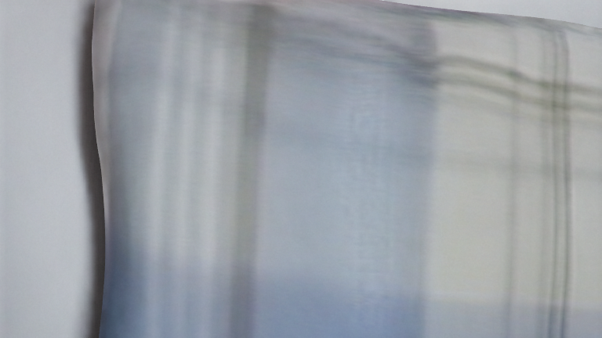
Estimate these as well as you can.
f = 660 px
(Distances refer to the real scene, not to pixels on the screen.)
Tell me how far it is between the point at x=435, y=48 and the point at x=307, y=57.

4 centimeters

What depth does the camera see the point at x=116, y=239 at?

14 centimeters

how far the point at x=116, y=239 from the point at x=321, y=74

6 centimeters

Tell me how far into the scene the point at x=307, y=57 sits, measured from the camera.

15 centimeters

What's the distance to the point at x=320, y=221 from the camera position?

15 centimeters

